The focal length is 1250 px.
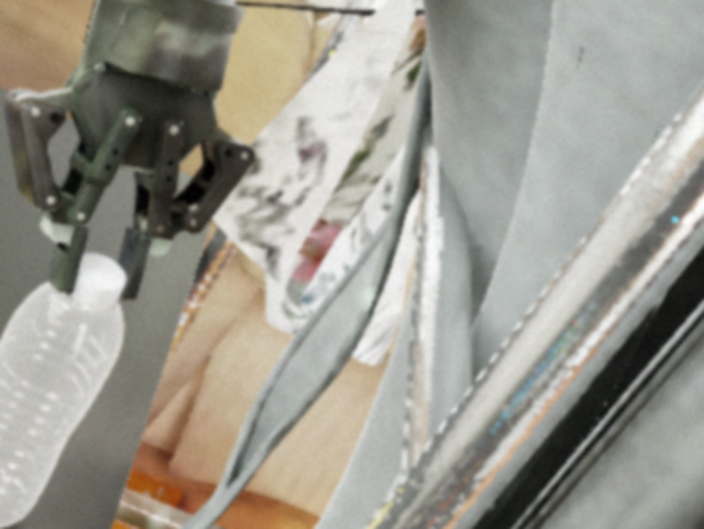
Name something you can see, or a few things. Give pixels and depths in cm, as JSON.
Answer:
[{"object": "water bottle", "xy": [78, 351], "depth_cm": 70.7}]

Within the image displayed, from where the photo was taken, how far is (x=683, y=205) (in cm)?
28.9

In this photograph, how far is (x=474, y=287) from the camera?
1.577ft

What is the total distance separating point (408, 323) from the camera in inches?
21.62

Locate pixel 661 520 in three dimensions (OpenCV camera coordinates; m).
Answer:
(0.086, 0.072, 0.344)

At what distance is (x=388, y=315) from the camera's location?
820mm

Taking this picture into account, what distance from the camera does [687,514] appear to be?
0.342 meters

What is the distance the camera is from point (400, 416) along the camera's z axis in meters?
0.539

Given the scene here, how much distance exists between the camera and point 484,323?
434 millimetres

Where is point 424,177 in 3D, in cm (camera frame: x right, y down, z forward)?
(3.0, -3.5, 51.1)

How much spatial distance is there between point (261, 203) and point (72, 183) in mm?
125

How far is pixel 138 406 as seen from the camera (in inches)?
37.21
